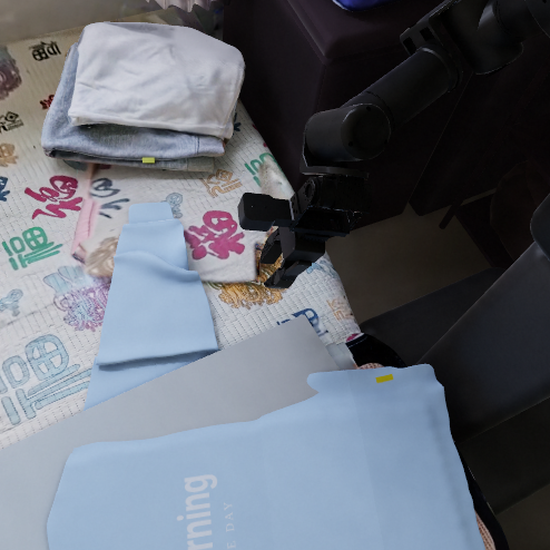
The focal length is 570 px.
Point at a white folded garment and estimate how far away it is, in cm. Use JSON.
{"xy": [194, 70], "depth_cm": 120.7}
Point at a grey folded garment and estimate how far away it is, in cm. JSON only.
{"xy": [168, 143], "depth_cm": 118.7}
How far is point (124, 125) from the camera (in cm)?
118.9
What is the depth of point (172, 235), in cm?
112.6
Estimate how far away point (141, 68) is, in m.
1.186
